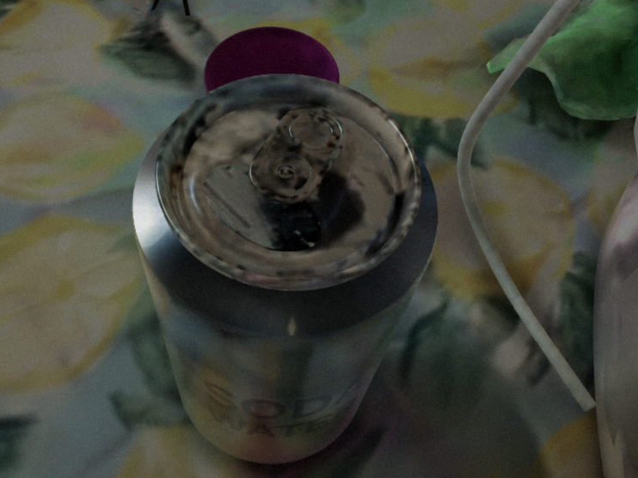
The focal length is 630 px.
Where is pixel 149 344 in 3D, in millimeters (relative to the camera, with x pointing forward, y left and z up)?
(231, 63, -39)

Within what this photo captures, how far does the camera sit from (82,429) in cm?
21.3

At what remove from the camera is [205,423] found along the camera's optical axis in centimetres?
18.8

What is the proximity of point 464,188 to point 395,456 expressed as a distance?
0.100m

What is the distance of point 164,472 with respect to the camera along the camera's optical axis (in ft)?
0.683

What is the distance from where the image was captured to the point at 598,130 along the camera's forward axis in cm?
31.1

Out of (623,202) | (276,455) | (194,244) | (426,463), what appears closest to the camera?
(194,244)

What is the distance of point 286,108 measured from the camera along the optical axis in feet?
0.458

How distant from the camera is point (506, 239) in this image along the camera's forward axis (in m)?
0.271

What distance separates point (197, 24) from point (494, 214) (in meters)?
0.177

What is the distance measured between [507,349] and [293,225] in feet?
0.495

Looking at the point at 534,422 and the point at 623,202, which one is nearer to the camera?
the point at 534,422

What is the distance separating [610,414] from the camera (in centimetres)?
21.6

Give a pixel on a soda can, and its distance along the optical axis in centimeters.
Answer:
[283, 288], 11.4 centimeters

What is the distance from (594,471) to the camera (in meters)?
0.223

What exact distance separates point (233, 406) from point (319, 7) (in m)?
0.250

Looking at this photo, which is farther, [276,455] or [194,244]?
[276,455]

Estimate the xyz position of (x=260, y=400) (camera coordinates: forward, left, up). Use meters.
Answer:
(0.149, 0.014, -0.038)
